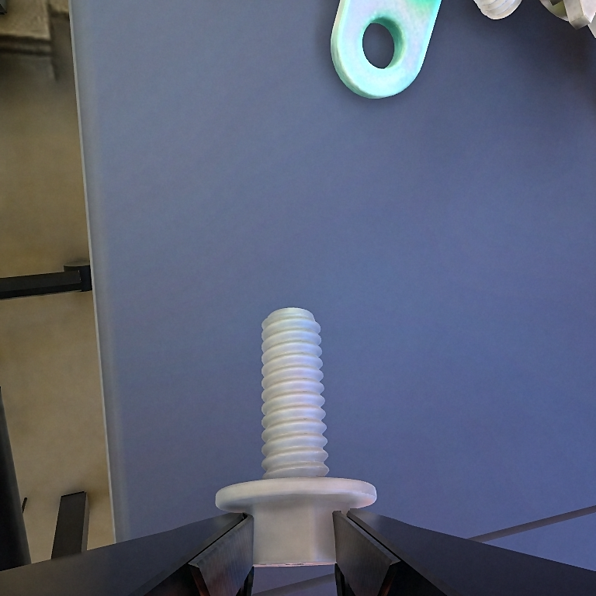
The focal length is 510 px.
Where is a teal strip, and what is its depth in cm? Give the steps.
Pixel: (351, 69)
Edges: (330, 49), (426, 49)
Apparent span = 426 - 330 = 96 px
Physical span ≈ 3.4 cm
Depth = focal length * physical span / apparent span = 510 * 3.4 / 96 = 18.1 cm
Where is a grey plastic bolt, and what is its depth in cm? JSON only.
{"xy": [300, 524], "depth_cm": 9.5}
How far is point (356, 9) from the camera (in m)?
0.165
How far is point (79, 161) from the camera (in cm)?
77.9
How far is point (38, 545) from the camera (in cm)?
91.0
